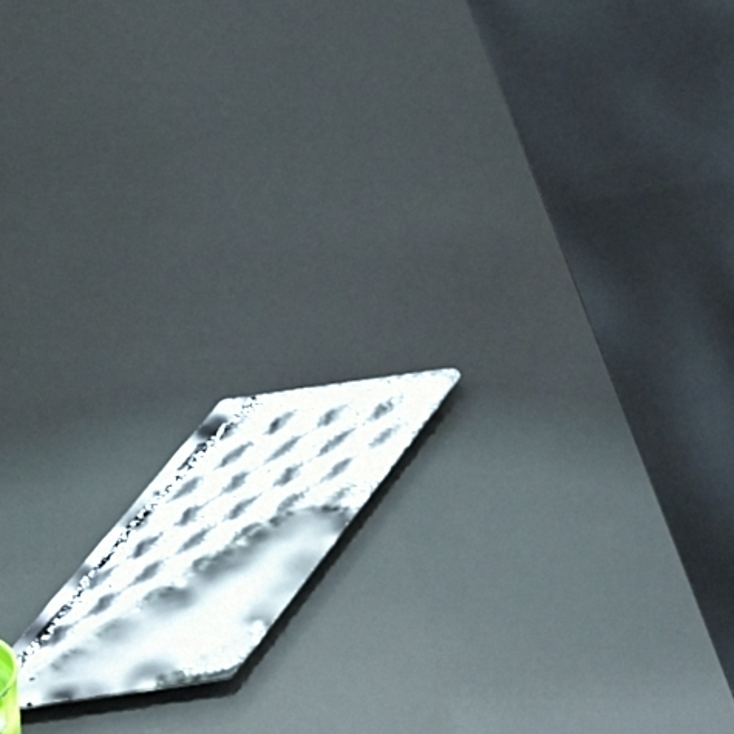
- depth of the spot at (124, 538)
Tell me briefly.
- Around 2.45m.
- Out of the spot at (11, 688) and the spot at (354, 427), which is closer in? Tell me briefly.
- The spot at (11, 688), by the look of it.
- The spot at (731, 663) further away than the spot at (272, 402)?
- Yes.
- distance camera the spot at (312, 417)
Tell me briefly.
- Somewhere near 2.57m.
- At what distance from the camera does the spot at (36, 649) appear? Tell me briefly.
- Depth: 2.35m.
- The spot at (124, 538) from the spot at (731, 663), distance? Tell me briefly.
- Straight line: 1.39m.
